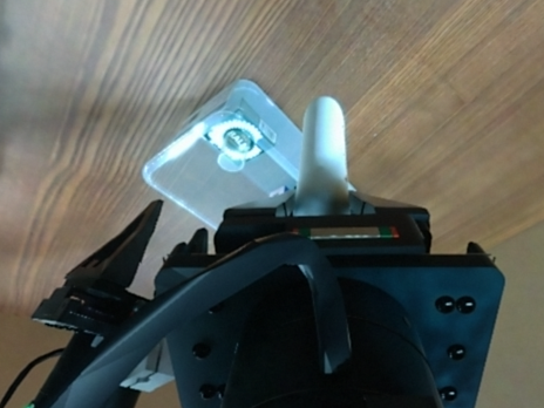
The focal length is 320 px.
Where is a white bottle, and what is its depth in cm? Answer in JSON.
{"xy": [320, 167], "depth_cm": 16.8}
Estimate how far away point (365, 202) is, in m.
0.136
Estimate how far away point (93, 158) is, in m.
0.441
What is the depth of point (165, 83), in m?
0.369
